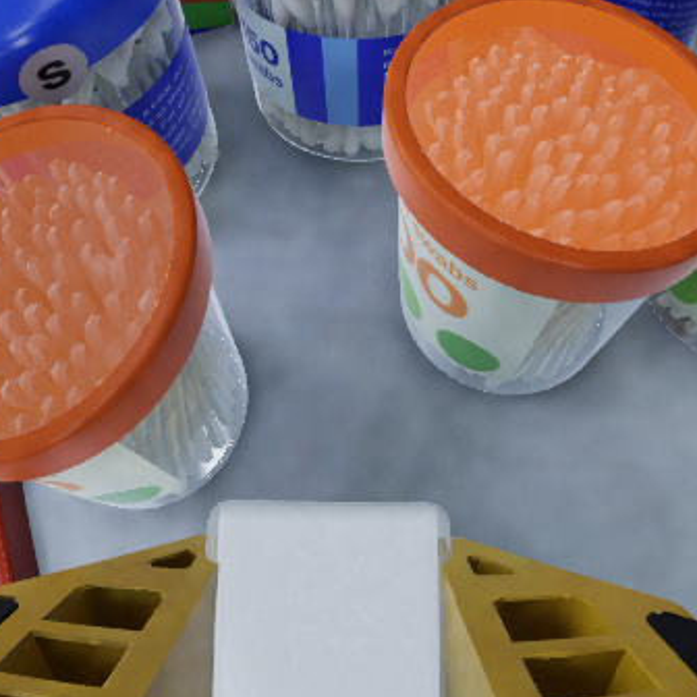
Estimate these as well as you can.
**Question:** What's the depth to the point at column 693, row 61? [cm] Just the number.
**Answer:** 11.2

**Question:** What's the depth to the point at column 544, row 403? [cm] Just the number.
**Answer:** 16.9

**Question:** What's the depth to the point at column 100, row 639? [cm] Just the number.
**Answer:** 5.9

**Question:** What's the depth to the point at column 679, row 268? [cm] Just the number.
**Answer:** 9.8

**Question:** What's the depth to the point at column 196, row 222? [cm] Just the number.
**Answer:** 10.0

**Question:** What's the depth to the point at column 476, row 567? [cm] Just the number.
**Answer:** 8.3

